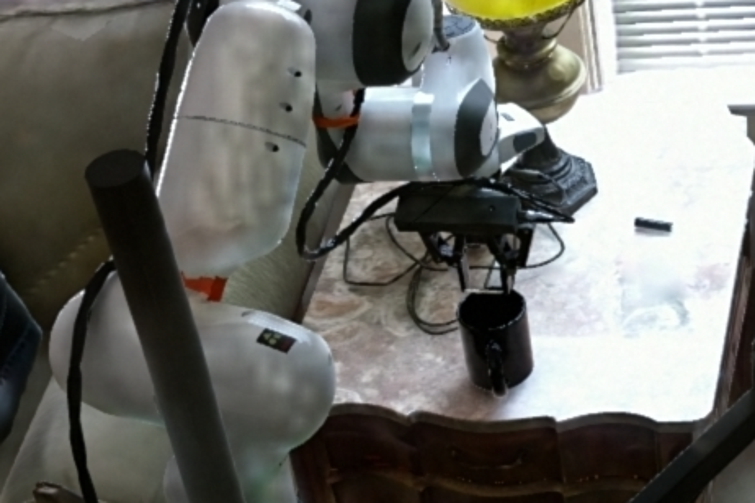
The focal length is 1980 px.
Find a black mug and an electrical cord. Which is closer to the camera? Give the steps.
Black mug: pixel (500, 335), depth ≈ 229.6 cm
Electrical cord: pixel (417, 273), depth ≈ 253.6 cm
Comparison: 229.6 < 253.6
Closer: black mug
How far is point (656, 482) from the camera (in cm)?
132.1
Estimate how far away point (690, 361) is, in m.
2.330
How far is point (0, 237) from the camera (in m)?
2.626
